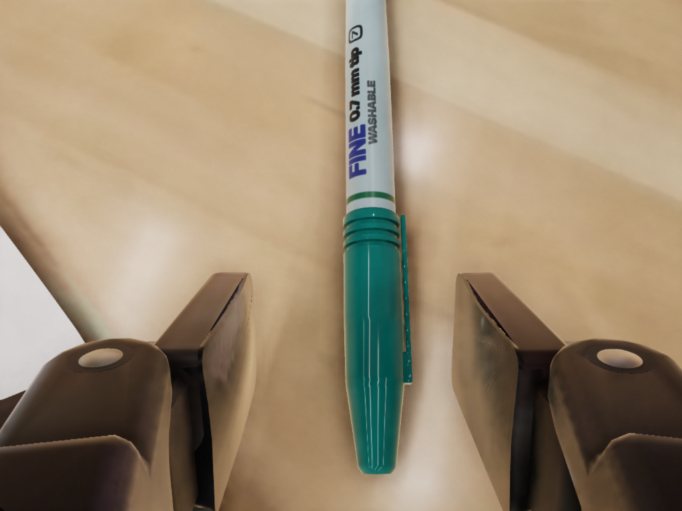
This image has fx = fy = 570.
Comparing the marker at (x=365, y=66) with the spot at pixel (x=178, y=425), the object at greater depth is the marker at (x=365, y=66).
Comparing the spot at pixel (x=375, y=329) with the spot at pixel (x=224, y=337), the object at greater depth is the spot at pixel (x=375, y=329).
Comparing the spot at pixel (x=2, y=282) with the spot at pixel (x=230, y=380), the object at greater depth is the spot at pixel (x=2, y=282).
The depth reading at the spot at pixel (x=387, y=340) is 10.9cm.
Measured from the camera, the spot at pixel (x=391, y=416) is 10.6cm away.
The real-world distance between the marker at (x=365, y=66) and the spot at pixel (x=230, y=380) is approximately 8.2cm.
